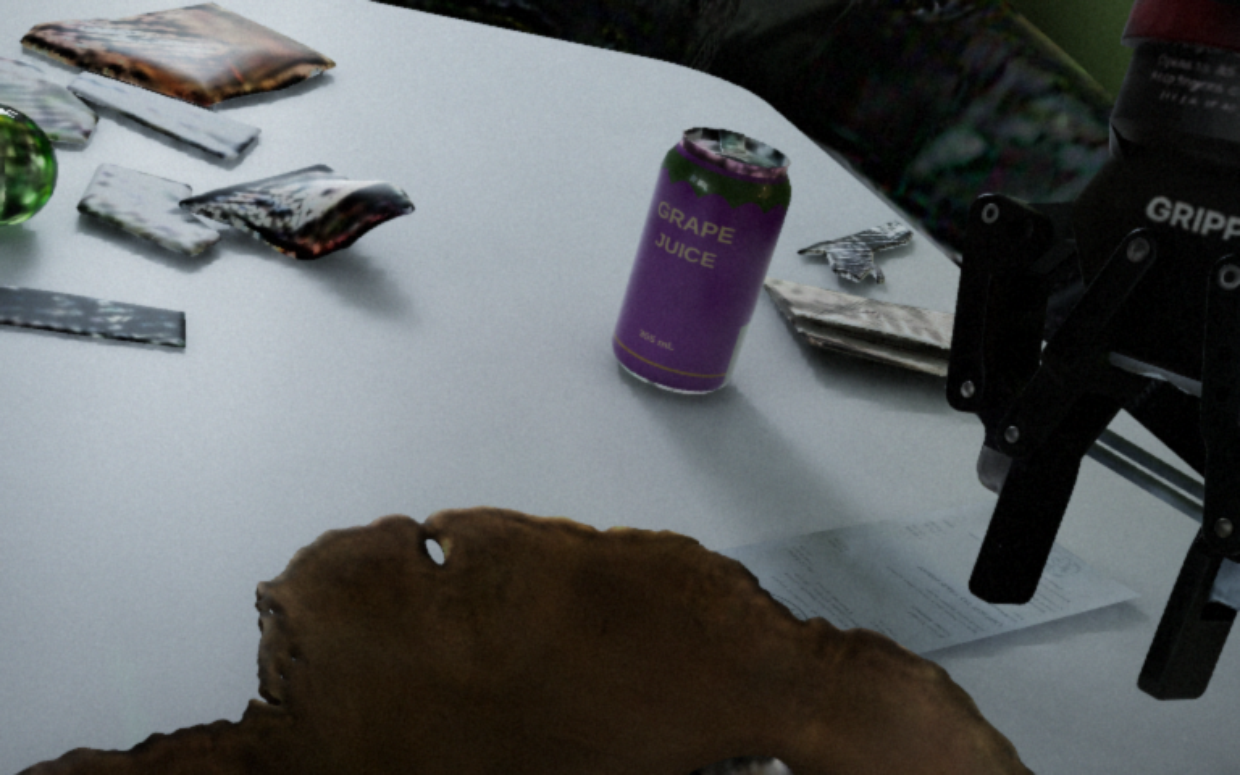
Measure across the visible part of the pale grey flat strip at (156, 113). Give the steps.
Real span ≈ 12.1 cm
Opposite edges: (68, 84), (248, 145)
Span in pixels = √((248 − 68)² + (145 − 84)²) = 190 px
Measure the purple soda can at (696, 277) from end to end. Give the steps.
Real span ≈ 13.1 cm
Opposite edges: (662, 389), (740, 134)
Span in pixels = √((740 − 662)² + (389 − 134)²) = 267 px
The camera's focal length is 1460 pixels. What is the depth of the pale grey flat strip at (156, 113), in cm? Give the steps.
Distance = focal length × real span ÷ span in pixels = 1460 × 12.1 ÷ 190 = 93.0 cm
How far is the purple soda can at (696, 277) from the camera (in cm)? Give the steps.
Distance = focal length × real span ÷ span in pixels = 1460 × 13.1 ÷ 267 = 71.6 cm
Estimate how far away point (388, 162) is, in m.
0.94
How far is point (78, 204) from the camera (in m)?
0.73
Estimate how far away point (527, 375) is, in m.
0.71
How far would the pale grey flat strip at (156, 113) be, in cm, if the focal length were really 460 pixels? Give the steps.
Distance = focal length × real span ÷ span in pixels = 460 × 12.1 ÷ 190 = 29.3 cm
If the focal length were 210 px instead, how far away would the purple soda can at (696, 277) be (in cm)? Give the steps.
Distance = focal length × real span ÷ span in pixels = 210 × 13.1 ÷ 267 = 10.3 cm
